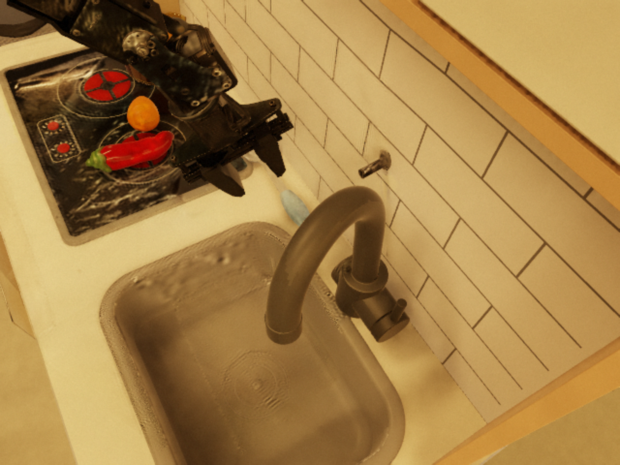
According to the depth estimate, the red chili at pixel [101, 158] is 476 mm from the camera.
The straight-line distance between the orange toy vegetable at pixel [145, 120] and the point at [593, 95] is 454 mm.
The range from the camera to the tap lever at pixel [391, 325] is 378 mm.
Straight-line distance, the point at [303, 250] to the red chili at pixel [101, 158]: 301 mm.
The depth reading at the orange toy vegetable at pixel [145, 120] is 508 mm.
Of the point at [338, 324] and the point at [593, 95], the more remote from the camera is the point at [338, 324].
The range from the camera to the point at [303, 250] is 265 mm.
